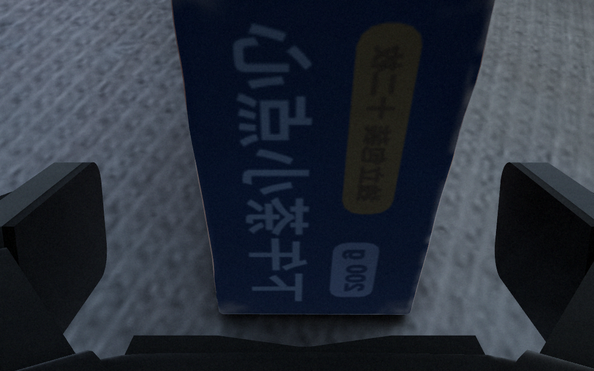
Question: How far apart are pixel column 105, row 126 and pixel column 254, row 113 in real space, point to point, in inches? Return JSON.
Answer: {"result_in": 4.5}

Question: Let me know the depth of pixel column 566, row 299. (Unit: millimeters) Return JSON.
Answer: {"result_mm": 93}

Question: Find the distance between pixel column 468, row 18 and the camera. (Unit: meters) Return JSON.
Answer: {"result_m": 0.098}

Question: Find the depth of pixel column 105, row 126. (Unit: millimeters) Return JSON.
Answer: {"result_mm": 213}

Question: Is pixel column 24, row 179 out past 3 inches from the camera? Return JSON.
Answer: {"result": true}

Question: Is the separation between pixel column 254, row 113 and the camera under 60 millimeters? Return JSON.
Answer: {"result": false}

